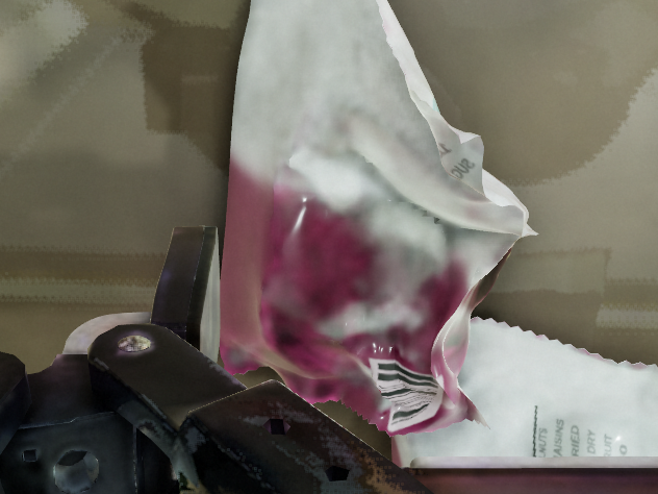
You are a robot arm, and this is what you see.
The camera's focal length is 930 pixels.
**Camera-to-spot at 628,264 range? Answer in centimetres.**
21.6

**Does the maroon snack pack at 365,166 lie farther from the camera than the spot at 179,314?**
yes

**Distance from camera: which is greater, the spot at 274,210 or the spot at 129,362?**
spot at 274,210

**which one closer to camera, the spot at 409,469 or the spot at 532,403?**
spot at 409,469

